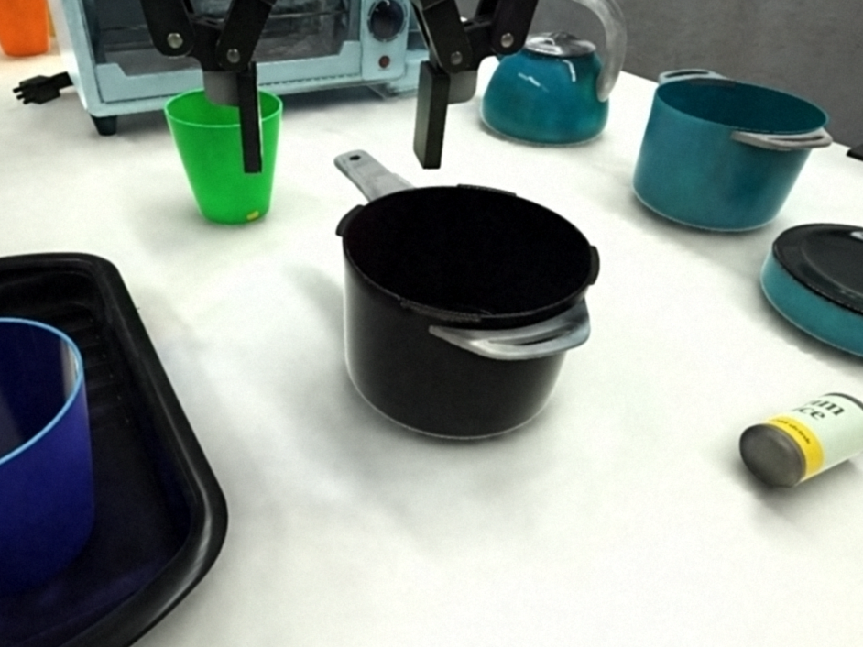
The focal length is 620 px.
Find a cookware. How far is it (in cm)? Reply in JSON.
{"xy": [835, 261], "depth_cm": 37.7}
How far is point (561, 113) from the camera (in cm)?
56.3
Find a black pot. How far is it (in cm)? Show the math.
Location: (419, 324)
Opposite edges: (343, 277), (582, 344)
Apparent size = √((582 - 343)² + (344 - 277)²) = 248 px
True size ≈ 10.2 cm
Distance = focal length · true size / apparent size = 620 · 10.2 / 248 = 25.5 cm
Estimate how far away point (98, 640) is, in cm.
18.8
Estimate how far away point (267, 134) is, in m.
0.410
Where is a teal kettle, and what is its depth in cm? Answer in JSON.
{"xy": [561, 106], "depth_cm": 56.1}
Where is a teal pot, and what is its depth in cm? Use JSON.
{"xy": [737, 166], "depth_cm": 42.2}
